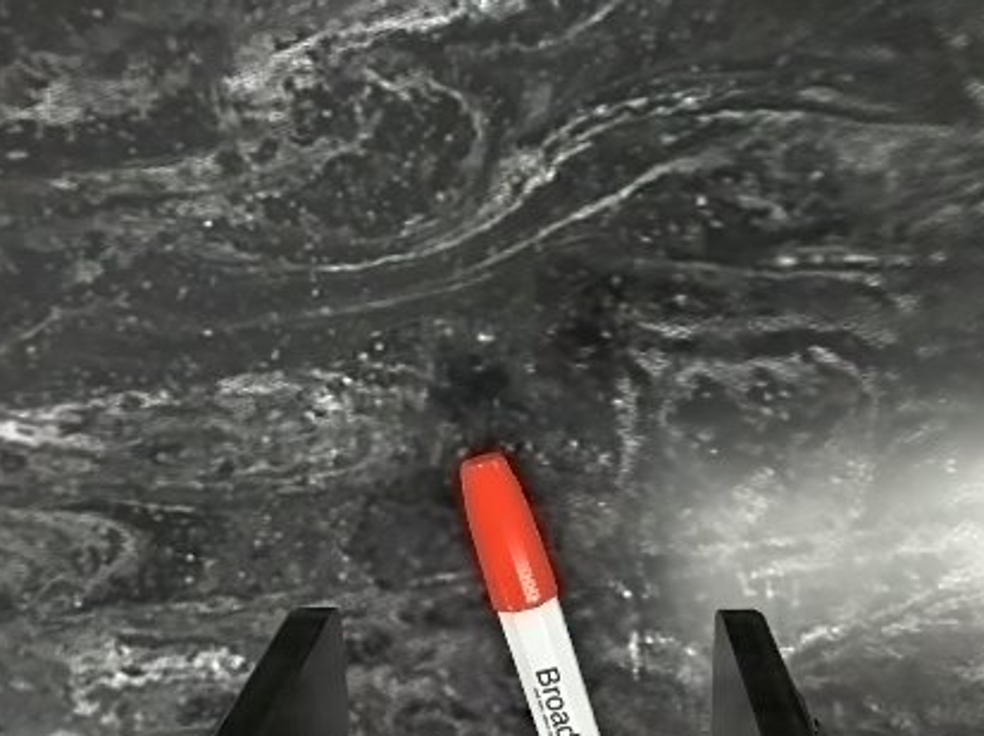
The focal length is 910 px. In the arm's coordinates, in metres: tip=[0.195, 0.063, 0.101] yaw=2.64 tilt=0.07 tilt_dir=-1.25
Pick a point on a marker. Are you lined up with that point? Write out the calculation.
Marker: pixel (565, 718)
Spot straight below the gripper: (581, 424)
Offset right in the image ≈ -0.003 m
Offset up in the image ≈ -0.098 m
Image right, in the arm's axes = (cos(yaw), sin(yaw)) = (cos(2.64), sin(2.64)) = (-0.877, 0.481)
Image up, in the arm's axes = (-sin(yaw), cos(yaw)) = (-0.481, -0.877)
Move = offset right × image right + offset up × image up = -0.003 × (-0.877, 0.481) + (-0.098) × (-0.481, -0.877) = (0.050, 0.085) m
Target = tip + move = (0.195, 0.063) + (0.050, 0.085) = (0.245, 0.148) m
Distance to move = √(0.050² + 0.085²) = 0.099 m
Lined up (within 0.02 m)? 0.099 ≥ 0.02, so no
